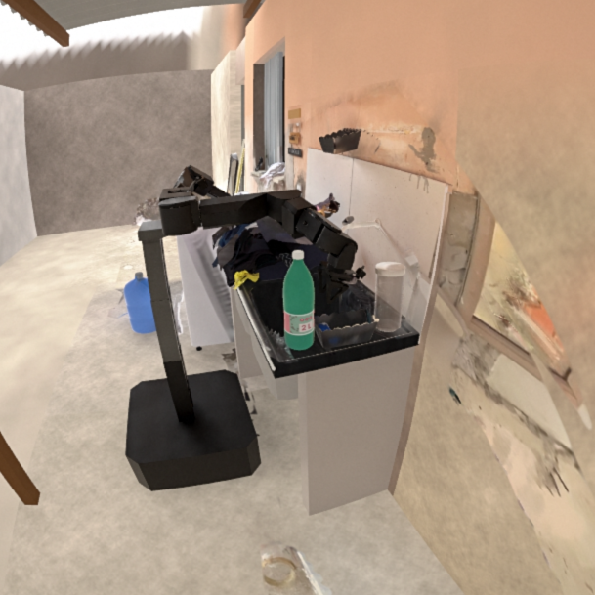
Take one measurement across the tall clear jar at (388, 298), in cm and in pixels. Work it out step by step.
Real size ≈ 22.4 cm
Edges: (388, 332), (390, 261)
Apparent size = √((390 − 388)² + (332 − 261)²) = 71 px
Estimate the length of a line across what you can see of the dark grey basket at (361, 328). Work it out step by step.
Real size ≈ 18.9 cm
Edges: (315, 332), (378, 322)
Apparent size = √((378 − 315)² + (332 − 322)²) = 64 px
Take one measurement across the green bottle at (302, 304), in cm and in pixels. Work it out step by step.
Real size ≈ 8.5 cm
Edges: (283, 304), (313, 304)
Apparent size = 313 − 283 = 30 px
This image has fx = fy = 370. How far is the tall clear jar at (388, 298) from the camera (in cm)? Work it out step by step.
Distance = focal length × real size ÷ apparent size = 370 × 22.4 ÷ 71 = 116.7 cm
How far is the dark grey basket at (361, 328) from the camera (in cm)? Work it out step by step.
Distance = focal length × real size ÷ apparent size = 370 × 18.9 ÷ 64 = 109.3 cm
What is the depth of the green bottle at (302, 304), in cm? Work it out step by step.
Distance = focal length × real size ÷ apparent size = 370 × 8.5 ÷ 30 = 104.8 cm
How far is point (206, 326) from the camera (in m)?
2.441
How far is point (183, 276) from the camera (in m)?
2.281
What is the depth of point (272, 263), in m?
1.508
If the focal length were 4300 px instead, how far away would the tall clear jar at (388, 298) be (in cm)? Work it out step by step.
Distance = focal length × real size ÷ apparent size = 4300 × 22.4 ÷ 71 = 1356.6 cm
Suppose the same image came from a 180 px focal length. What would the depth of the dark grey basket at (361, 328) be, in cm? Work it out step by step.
Distance = focal length × real size ÷ apparent size = 180 × 18.9 ÷ 64 = 53.2 cm
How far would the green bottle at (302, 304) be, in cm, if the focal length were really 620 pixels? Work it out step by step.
Distance = focal length × real size ÷ apparent size = 620 × 8.5 ÷ 30 = 175.7 cm
